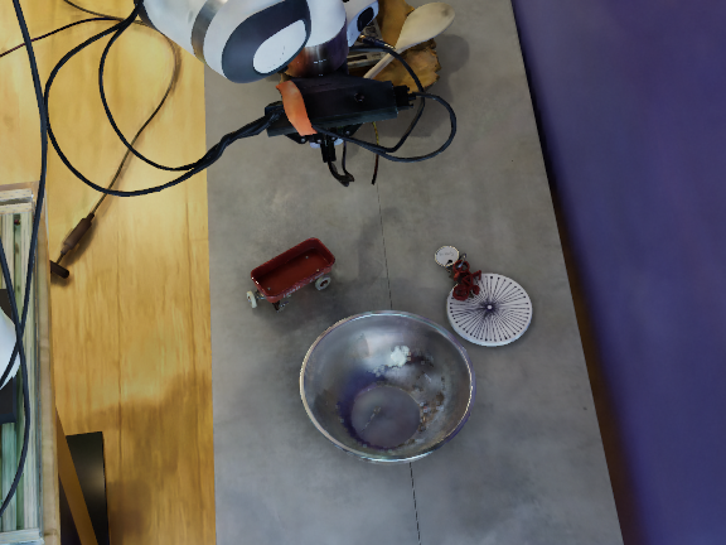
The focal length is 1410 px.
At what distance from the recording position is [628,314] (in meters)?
1.568

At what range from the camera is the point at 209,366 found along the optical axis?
256.7cm

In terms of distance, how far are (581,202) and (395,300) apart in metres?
0.258

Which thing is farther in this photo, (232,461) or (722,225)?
(232,461)

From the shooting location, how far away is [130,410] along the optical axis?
2511 millimetres

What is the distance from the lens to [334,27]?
1.487m

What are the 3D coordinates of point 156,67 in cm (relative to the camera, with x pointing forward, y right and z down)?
(300.5, -43.9, -43.7)

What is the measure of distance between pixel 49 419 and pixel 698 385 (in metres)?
0.727

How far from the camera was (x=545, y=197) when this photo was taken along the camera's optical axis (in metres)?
1.837

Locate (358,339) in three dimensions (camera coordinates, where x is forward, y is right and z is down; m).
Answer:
(1.653, -0.005, 0.079)

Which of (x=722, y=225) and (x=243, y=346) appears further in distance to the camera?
(x=243, y=346)

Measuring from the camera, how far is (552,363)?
168.8cm

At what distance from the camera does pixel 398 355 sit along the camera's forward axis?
166.5 cm

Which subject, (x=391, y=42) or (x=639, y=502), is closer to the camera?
(x=639, y=502)

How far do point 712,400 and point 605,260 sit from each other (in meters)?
0.378

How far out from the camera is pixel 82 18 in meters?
3.090

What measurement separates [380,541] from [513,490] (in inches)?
6.43

